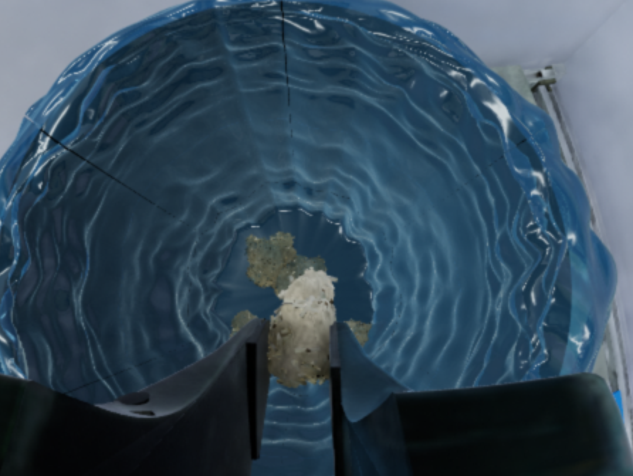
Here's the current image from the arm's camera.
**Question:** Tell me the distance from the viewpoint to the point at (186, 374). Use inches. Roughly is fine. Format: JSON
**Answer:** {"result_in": 3}

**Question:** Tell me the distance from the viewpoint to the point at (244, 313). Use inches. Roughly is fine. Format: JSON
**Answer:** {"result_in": 15}

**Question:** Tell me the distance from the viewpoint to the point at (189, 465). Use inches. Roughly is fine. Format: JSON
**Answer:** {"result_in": 3}

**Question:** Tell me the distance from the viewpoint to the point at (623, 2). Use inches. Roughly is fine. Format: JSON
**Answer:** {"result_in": 13}

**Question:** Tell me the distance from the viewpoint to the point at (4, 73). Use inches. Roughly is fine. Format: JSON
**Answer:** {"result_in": 10}

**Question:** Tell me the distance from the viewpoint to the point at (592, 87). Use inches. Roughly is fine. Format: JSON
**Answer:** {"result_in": 17}

